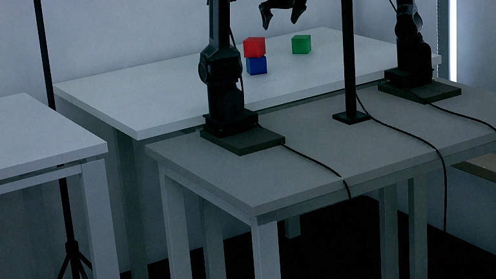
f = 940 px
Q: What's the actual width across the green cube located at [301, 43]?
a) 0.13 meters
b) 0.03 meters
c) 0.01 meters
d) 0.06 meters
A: d
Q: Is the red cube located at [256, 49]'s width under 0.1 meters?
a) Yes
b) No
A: a
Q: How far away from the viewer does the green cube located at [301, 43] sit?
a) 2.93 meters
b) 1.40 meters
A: a
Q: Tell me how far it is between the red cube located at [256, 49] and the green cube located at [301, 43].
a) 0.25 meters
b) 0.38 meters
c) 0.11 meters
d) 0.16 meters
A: a
